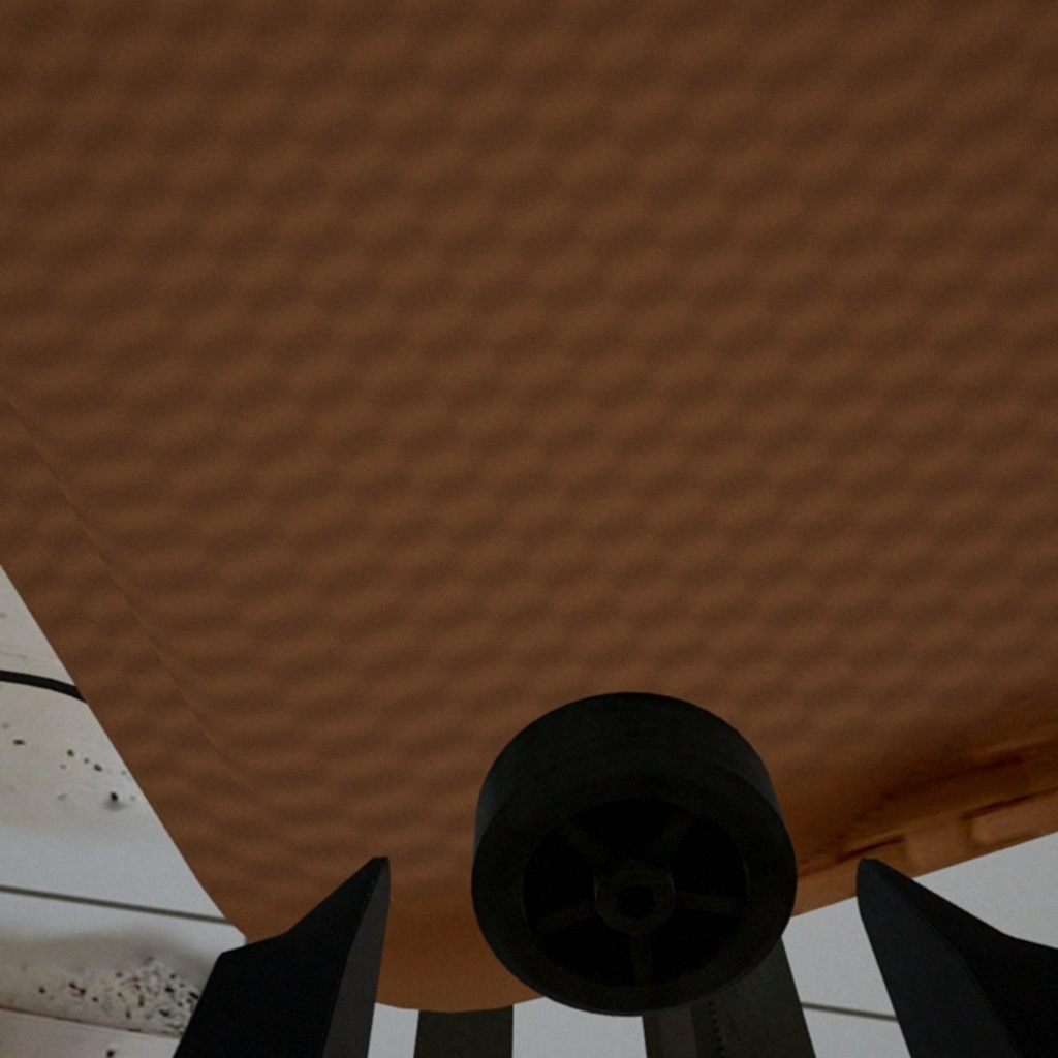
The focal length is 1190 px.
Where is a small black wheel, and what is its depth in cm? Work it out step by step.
Position in the image: (604, 895)
Opposite edges: (634, 692), (634, 1016)
Size in the image = 1016 - 692 = 324 px
Physical size: about 4.2 cm
Depth = focal length * physical size / size in the image = 1190 * 4.2 / 324 = 15.4 cm
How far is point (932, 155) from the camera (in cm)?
13.1
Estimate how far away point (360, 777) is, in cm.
16.1
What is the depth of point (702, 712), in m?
0.153
